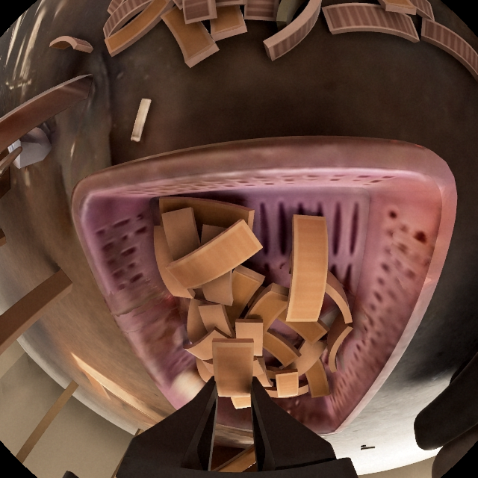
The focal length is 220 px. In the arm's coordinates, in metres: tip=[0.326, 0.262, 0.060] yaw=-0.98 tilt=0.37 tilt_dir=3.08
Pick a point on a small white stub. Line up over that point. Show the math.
Small white stub: pixel (143, 102)
Where the gripper would land: (249, 329)
Error right in the image ~ -0.082 m
Error up in the image ~ 0.166 m
Image right, in the arm's axes = (cos(yaw), sin(yaw)) = (cos(-0.98), sin(-0.98)) = (0.557, -0.830)
Image up, in the arm's axes = (-sin(yaw), cos(yaw)) = (0.830, 0.557)
Move = error right * image right + error up * image up = -0.082 * (0.557, -0.830) + 0.166 * (0.830, 0.557) = (0.092, 0.161) m
Goal = tip + move = (0.326, 0.262) + (0.092, 0.161) = (0.418, 0.423) m
Length of the move = sqrt(0.092**2 + 0.161**2) = 0.185 m
Lined up before the move (within 0.02 m)? 0.185 >= 0.02, so no
